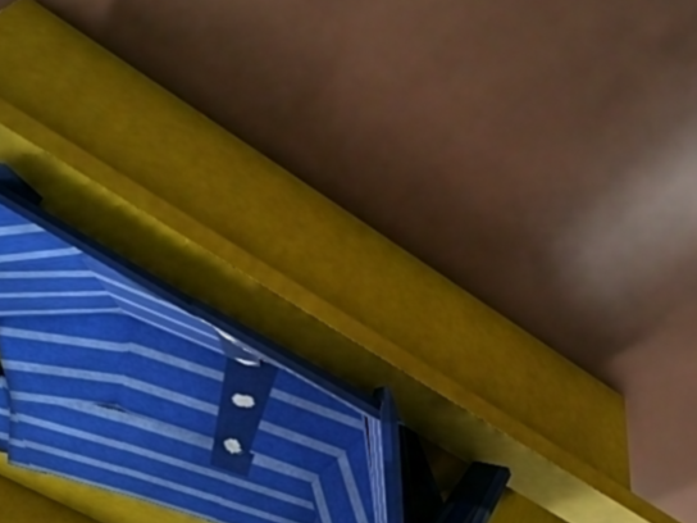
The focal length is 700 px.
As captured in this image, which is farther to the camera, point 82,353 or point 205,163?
point 82,353

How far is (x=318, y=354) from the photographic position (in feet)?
0.701

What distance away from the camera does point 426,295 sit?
0.258m

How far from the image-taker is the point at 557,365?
0.278 m

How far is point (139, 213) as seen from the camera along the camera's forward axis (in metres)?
0.192

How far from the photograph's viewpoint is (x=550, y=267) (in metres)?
0.256

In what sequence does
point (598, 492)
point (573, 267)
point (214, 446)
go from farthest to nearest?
point (214, 446), point (573, 267), point (598, 492)

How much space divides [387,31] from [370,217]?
0.236 ft

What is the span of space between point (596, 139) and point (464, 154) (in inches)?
1.69

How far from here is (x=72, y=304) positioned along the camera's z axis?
0.301 m

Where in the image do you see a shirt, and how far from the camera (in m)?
[127,401], 0.358 m

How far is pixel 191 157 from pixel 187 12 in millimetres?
45

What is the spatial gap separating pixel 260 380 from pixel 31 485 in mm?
235

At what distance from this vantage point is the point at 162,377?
34.0 centimetres

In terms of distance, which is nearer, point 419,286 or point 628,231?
point 628,231

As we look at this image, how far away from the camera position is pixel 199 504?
40.4cm

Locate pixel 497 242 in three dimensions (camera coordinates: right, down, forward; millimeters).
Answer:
(55, -7, 254)

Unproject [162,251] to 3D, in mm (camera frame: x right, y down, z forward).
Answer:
(-52, -3, 200)
